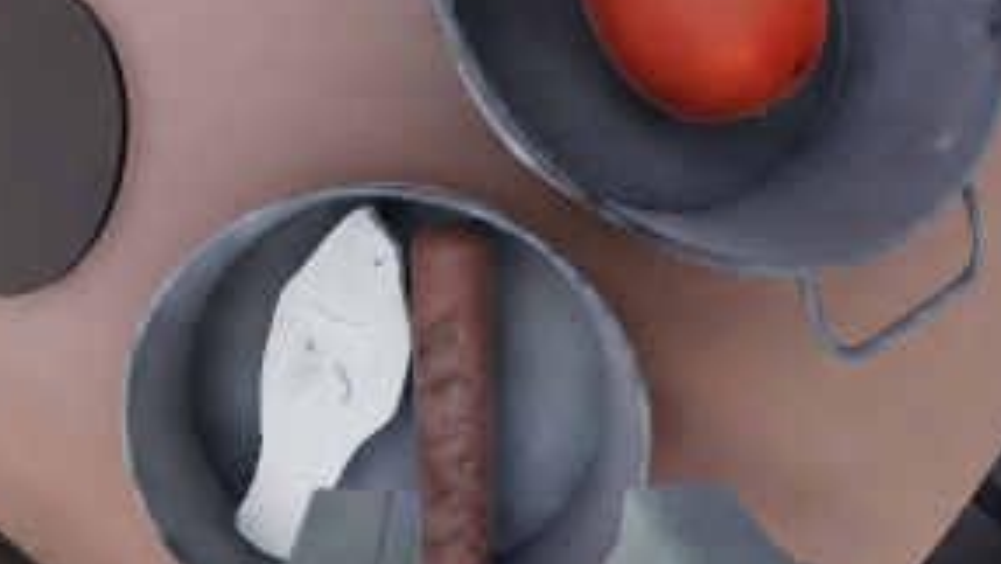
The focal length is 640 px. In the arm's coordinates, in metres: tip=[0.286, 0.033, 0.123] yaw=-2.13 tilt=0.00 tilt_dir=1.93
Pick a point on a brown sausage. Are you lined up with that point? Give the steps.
Brown sausage: pixel (442, 355)
Going straight down, the gripper lands at: (490, 347)
Gap right in the picture ≈ -0.011 m
Gap up in the picture ≈ -0.001 m
Picture right, in the arm's axes = (cos(yaw), sin(yaw)) = (cos(-2.13), sin(-2.13)) = (-0.531, -0.848)
Picture up, in the arm's axes = (-sin(yaw), cos(yaw)) = (0.848, -0.531)
Move = gap right × picture right + gap up × picture up = -0.011 × (-0.531, -0.848) + (-0.001) × (0.848, -0.531) = (0.005, 0.010) m
New position = tip + move = (0.286, 0.033) + (0.005, 0.010) = (0.291, 0.043) m
Length of the move = √(0.005² + 0.010²) = 0.011 m
Lined up (within 0.02 m)? 0.011 < 0.02, so yes
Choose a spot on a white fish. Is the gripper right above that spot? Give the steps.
White fish: pixel (358, 299)
Going straight down, the gripper lands at: (490, 347)
Gap right in the picture ≈ -0.031 m
Gap up in the picture ≈ 0.011 m
Picture right, in the arm's axes = (cos(yaw), sin(yaw)) = (cos(-2.13), sin(-2.13)) = (-0.531, -0.848)
Picture up, in the arm's axes = (-sin(yaw), cos(yaw)) = (0.848, -0.531)
Move = gap right × picture right + gap up × picture up = -0.031 × (-0.531, -0.848) + 0.011 × (0.848, -0.531) = (0.026, 0.020) m
New position = tip + move = (0.286, 0.033) + (0.026, 0.020) = (0.312, 0.053) m
Length of the move = √(0.026² + 0.020²) = 0.033 m
Lined up (within 0.02 m)? 0.033 ≥ 0.02, so no
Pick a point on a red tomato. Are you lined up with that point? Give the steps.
Red tomato: pixel (663, 1)
Going straight down, the gripper lands at: (490, 347)
Gap right in the picture ≈ 0.031 m
Gap up in the picture ≈ 0.073 m
Picture right, in the arm's axes = (cos(yaw), sin(yaw)) = (cos(-2.13), sin(-2.13)) = (-0.531, -0.848)
Picture up, in the arm's axes = (-sin(yaw), cos(yaw)) = (0.848, -0.531)
Move = gap right × picture right + gap up × picture up = 0.031 × (-0.531, -0.848) + 0.073 × (0.848, -0.531) = (0.045, -0.065) m
New position = tip + move = (0.286, 0.033) + (0.045, -0.065) = (0.331, -0.032) m
Length of the move = √(0.045² + (-0.065)²) = 0.079 m
Lined up (within 0.02 m)? 0.079 ≥ 0.02, so no
